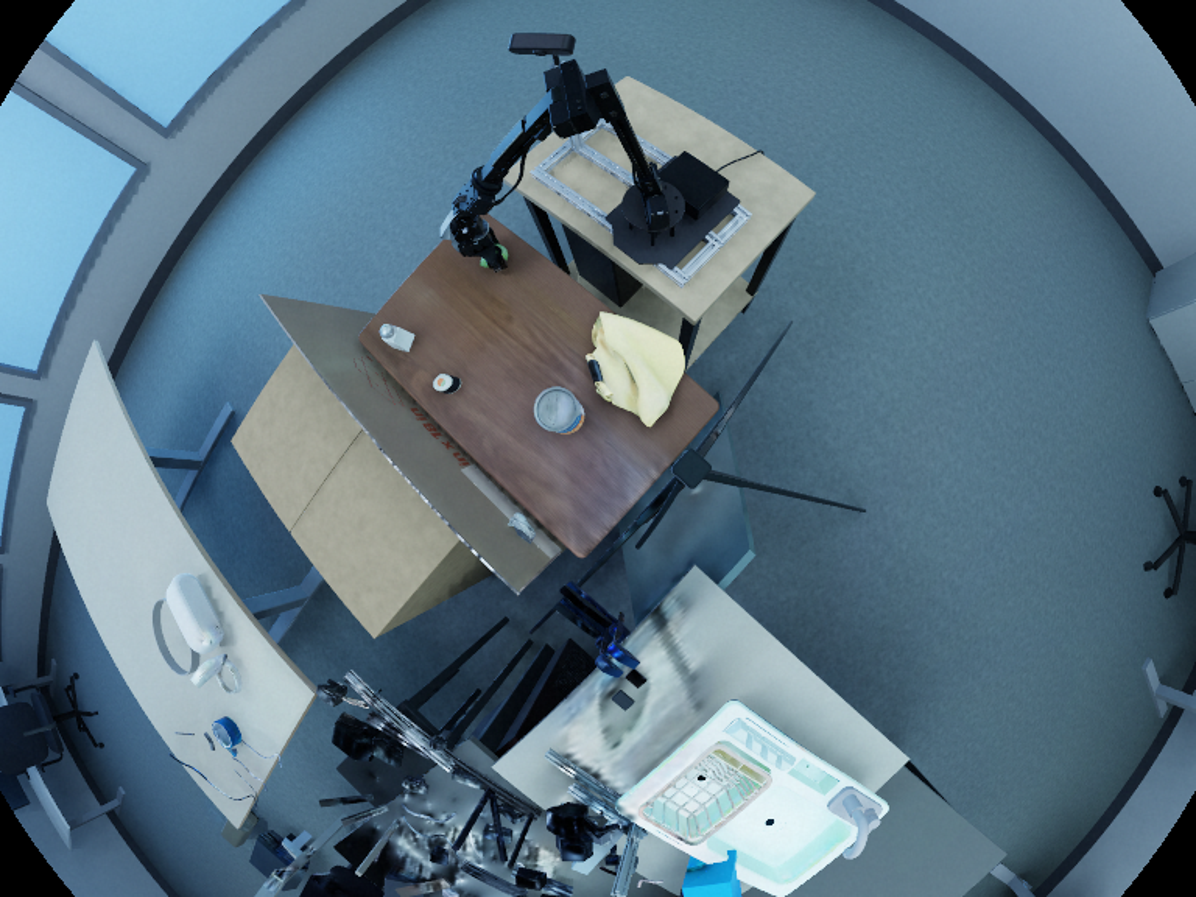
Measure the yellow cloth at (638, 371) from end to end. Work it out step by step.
Actual size ≈ 14.4 cm
Opposite edges: (594, 352), (675, 388)
Size in pixels = √((675 − 594)² + (388 − 352)²) = 89 px
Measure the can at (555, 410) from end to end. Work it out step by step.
Actual size ≈ 7.5 cm
Opposite edges: (534, 410), (583, 410)
Size in pixels = 583 − 534 = 49 px
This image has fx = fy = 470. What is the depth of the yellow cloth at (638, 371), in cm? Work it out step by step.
Depth = focal length × actual size / size in pixels = 470 × 14.4 / 89 = 76.0 cm
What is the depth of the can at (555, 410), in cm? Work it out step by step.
Depth = focal length × actual size / size in pixels = 470 × 7.5 / 49 = 71.9 cm
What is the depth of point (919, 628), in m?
1.29
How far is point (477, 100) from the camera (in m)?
1.62
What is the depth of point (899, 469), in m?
1.34
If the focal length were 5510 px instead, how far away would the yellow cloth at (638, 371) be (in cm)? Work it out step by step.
Depth = focal length × actual size / size in pixels = 5510 × 14.4 / 89 = 891.5 cm
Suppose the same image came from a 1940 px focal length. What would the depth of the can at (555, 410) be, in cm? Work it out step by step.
Depth = focal length × actual size / size in pixels = 1940 × 7.5 / 49 = 296.9 cm
